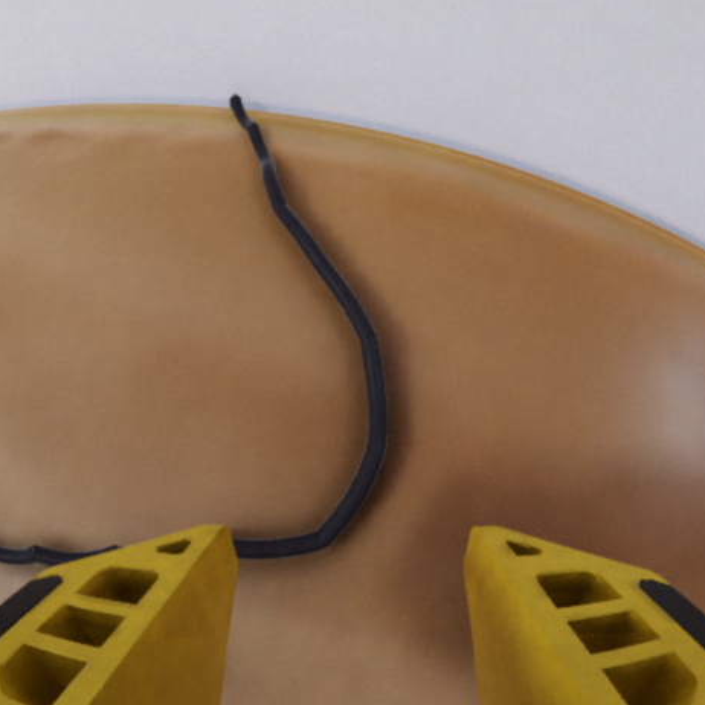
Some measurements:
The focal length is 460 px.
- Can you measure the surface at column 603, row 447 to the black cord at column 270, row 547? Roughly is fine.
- Just about 12 cm.
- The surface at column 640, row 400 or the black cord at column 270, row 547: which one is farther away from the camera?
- the surface at column 640, row 400
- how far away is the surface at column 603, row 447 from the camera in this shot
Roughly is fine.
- About 14 cm.
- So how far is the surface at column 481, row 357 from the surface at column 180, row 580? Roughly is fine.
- It comes to 13 cm.
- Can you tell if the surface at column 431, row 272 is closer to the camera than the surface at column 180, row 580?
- No
